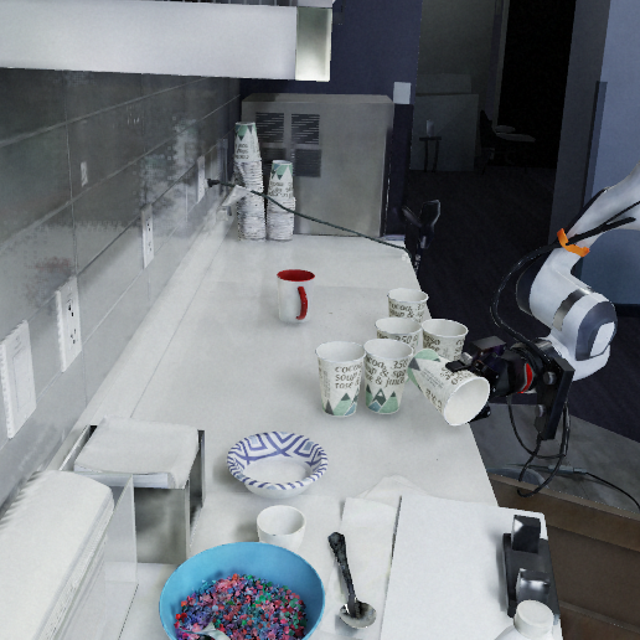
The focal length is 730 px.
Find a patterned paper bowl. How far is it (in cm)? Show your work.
Location: (295, 469)
Endpoints: (226, 465), (328, 465)
Span in pixels = 328 - 226 = 102 px
Real span ≈ 14.8 cm
Depth = focal length * real span / span in pixels = 730 * 14.8 / 102 = 105.9 cm
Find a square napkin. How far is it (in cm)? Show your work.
Location: (104, 453)
Endpoints: (88, 440), (194, 458)
Span in pixels = sqrt((194 - 88)^2 + (458 - 440)^2) = 108 px
Real span ≈ 13.7 cm
Depth = focal length * real span / span in pixels = 730 * 13.7 / 108 = 92.6 cm
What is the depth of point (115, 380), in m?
1.156
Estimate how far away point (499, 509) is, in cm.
103.4
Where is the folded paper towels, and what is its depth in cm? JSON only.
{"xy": [15, 609], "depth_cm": 58.0}
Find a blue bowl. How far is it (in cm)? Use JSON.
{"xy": [257, 562], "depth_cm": 85.2}
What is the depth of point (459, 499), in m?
1.065
